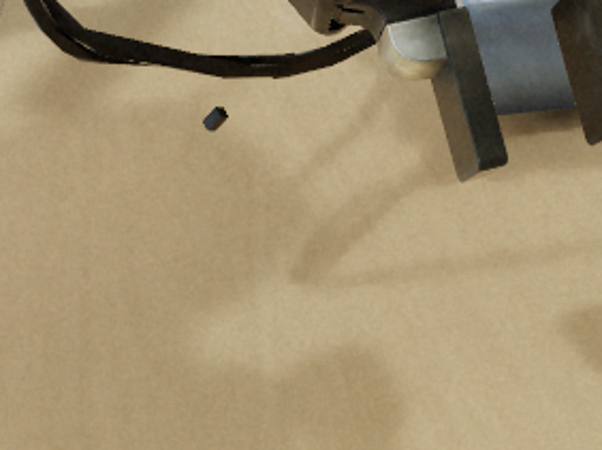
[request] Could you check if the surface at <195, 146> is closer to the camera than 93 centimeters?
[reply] yes
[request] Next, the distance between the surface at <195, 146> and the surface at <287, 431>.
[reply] 18.8 centimeters
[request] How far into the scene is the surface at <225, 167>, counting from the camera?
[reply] Around 40.5 centimeters.
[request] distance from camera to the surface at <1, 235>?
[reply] 38.8 centimeters from the camera.
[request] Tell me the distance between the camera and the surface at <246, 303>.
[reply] About 32.6 centimeters.
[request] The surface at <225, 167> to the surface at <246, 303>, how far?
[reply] Best guess: 9.7 centimeters.
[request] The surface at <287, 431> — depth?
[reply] Somewhere near 27.3 centimeters.
